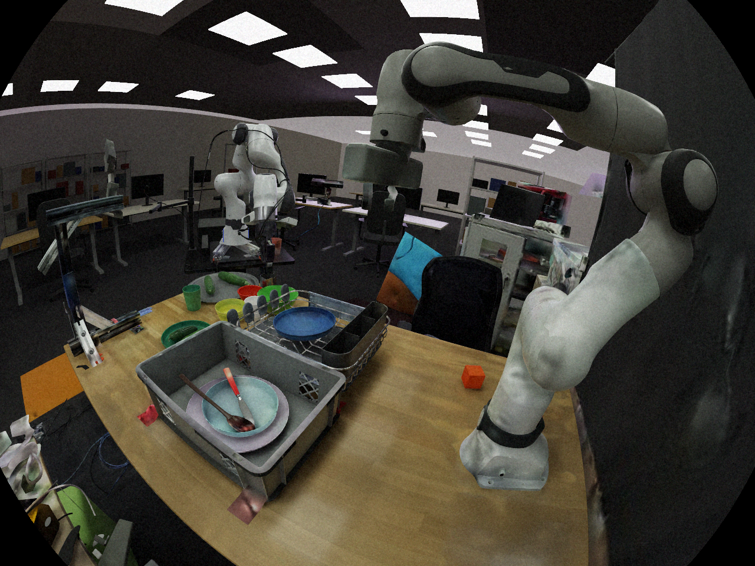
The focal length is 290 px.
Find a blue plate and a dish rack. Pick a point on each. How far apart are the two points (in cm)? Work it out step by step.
Blue plate: pixel (296, 318), depth ≈ 86.6 cm
Dish rack: pixel (347, 312), depth ≈ 93.5 cm
Difference across the image ≈ 15.3 cm
Depth difference = 93.5 - 86.6 = 6.9 cm
Straight-line distance = √(difference across the image² + depth difference²) = √(15.3² + 6.9²) = 16.8 cm
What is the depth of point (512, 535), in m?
0.349
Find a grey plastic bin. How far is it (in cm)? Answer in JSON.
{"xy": [271, 359], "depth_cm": 65.3}
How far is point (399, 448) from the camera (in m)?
0.557
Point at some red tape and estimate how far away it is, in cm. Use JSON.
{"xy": [242, 511], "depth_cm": 35.4}
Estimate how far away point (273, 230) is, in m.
0.934
